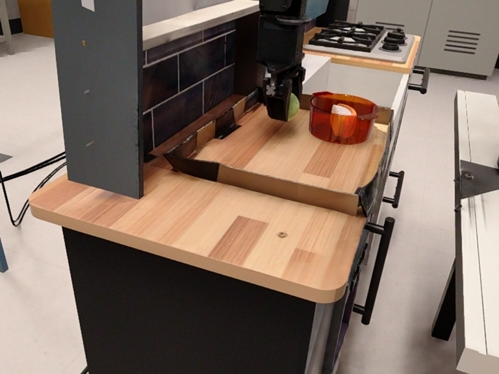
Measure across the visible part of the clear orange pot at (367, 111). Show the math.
Real size ~ 7.8 cm
Edge pixels: (309, 114), (373, 124)
Apparent size = sqrt((373 - 309)**2 + (124 - 114)**2) = 65 px
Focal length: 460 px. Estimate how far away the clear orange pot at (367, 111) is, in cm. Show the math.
Distance from the camera = focal length * real size / apparent size = 460 * 7.8 / 65 = 55.2 cm
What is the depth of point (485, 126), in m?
0.622
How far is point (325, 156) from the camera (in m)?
0.524
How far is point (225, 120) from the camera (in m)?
0.569
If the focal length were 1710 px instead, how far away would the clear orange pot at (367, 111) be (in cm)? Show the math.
Distance from the camera = focal length * real size / apparent size = 1710 * 7.8 / 65 = 205.2 cm
